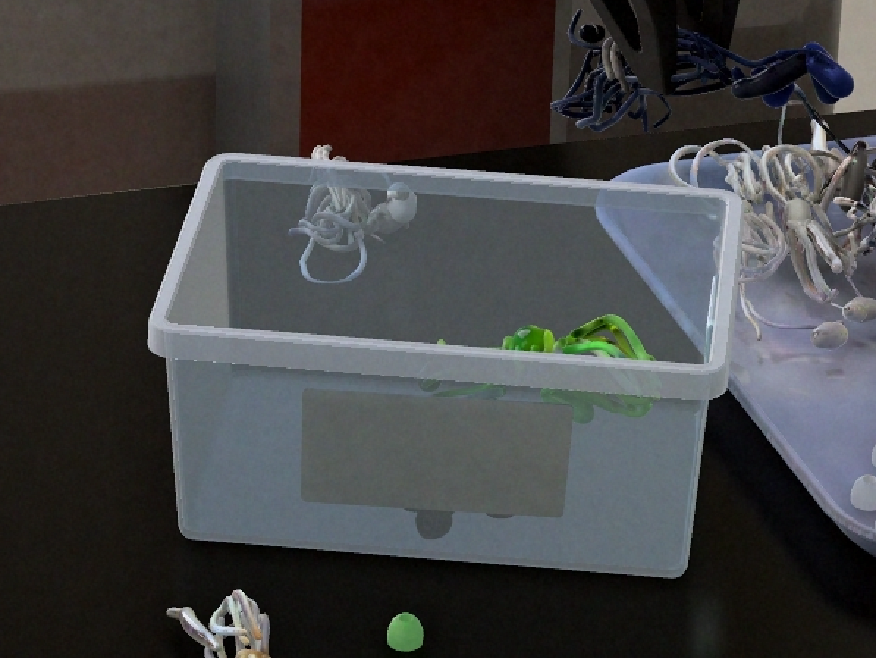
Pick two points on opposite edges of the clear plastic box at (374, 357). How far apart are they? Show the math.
Physical size ≈ 17.0 cm
Opposite edges: (148, 339), (727, 386)
Apparent size = √((727 − 148)² + (386 − 339)²) = 581 px
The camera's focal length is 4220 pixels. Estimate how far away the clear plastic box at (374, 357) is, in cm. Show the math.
Distance from the camera = focal length × physical size / apparent size = 4220 × 17.0 / 581 = 123.5 cm
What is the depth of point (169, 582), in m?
1.25
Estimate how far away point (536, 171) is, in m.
1.51
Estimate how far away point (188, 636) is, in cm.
122.7
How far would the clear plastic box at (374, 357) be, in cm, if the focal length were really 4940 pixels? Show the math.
Distance from the camera = focal length × physical size / apparent size = 4940 × 17.0 / 581 = 144.5 cm
